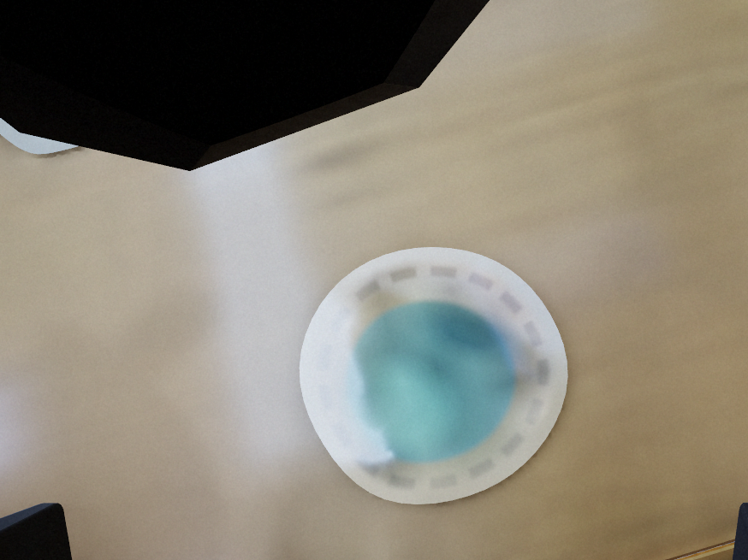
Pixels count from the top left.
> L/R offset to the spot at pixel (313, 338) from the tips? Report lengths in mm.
left 25
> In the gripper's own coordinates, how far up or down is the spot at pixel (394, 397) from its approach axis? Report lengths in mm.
down 16
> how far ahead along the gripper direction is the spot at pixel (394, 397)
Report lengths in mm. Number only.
76
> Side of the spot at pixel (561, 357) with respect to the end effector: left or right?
right
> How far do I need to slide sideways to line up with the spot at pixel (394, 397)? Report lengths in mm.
left 5
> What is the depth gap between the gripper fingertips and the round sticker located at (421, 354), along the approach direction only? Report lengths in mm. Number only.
81
